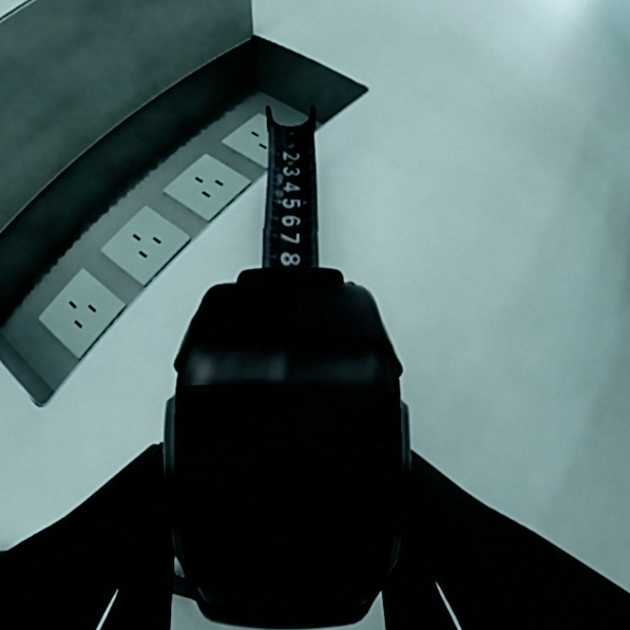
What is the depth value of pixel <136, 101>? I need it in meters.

0.238 m

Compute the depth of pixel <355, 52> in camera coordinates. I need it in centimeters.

29.2 cm

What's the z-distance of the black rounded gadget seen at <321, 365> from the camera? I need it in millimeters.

69 mm

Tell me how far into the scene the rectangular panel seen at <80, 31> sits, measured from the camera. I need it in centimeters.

16.7 cm

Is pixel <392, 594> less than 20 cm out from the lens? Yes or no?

yes

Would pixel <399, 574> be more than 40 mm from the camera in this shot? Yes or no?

yes

